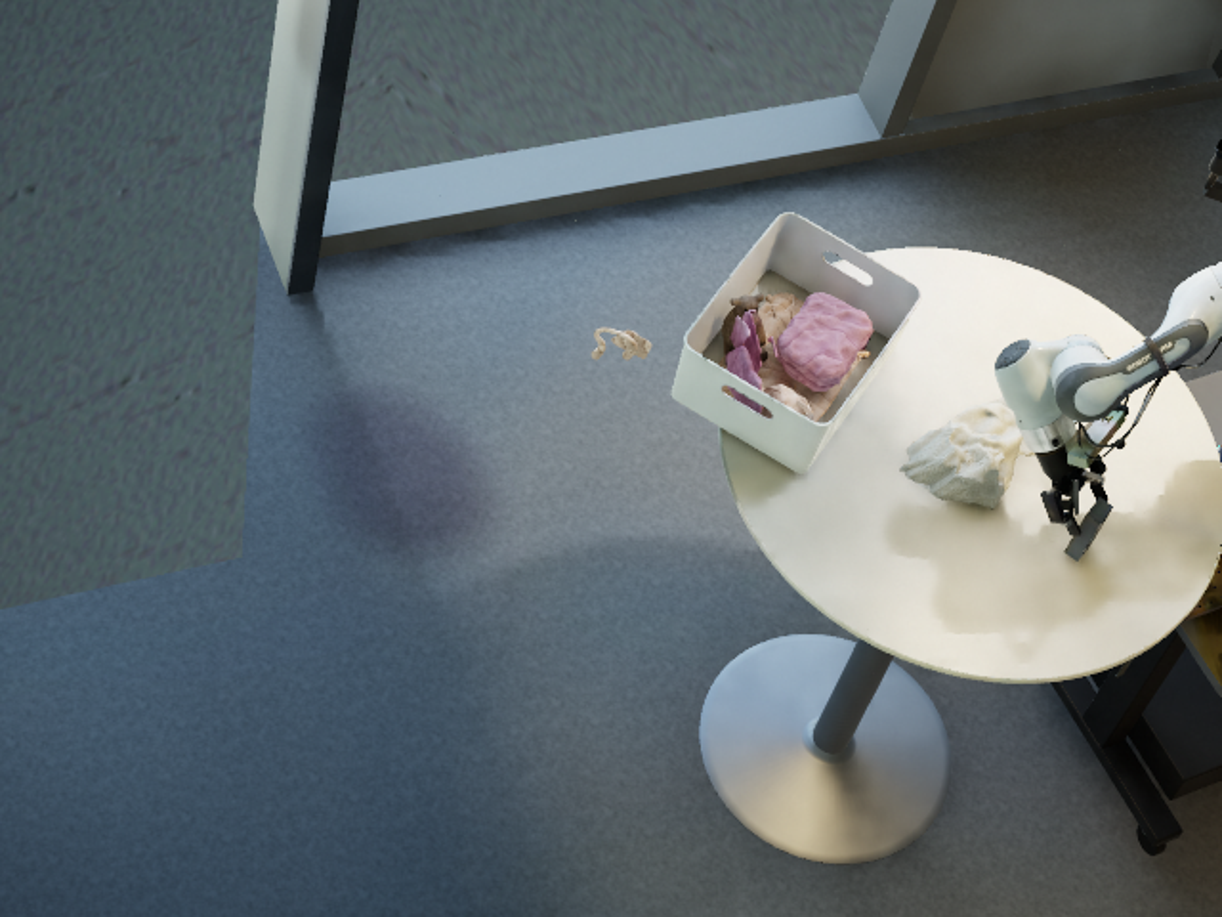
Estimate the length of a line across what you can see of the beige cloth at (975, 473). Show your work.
True size ≈ 17.5 cm
Opposite edges: (945, 424), (995, 505)
Size in the image = √((995 − 945)² + (505 − 424)²) = 95 px
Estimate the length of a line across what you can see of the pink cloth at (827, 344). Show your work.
True size ≈ 13.4 cm
Opposite edges: (796, 314), (851, 366)
Size in the image = √((851 − 796)² + (366 − 314)²) = 76 px
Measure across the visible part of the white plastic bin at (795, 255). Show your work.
True size ≈ 41.1 cm
Opposite edges: (733, 435), (848, 244)
Size in the image = √((848 − 733)² + (435 − 244)²) = 223 px
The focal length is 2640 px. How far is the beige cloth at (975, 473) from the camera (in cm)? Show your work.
Depth = focal length × true size ÷ size in the image = 2640 × 17.5 ÷ 95 = 486.3 cm
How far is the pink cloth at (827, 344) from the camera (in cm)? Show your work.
Depth = focal length × true size ÷ size in the image = 2640 × 13.4 ÷ 76 = 465.5 cm
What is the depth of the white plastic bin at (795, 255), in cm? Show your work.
Depth = focal length × true size ÷ size in the image = 2640 × 41.1 ÷ 223 = 486.6 cm
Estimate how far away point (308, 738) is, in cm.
530.7
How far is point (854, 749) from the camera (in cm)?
549.1
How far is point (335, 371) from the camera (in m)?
5.832
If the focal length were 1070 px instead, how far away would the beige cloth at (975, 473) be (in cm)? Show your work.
Depth = focal length × true size ÷ size in the image = 1070 × 17.5 ÷ 95 = 197.1 cm
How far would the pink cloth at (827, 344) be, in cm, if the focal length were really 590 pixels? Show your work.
Depth = focal length × true size ÷ size in the image = 590 × 13.4 ÷ 76 = 104.0 cm
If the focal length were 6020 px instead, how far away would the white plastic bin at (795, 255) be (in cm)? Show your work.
Depth = focal length × true size ÷ size in the image = 6020 × 41.1 ÷ 223 = 1109.5 cm
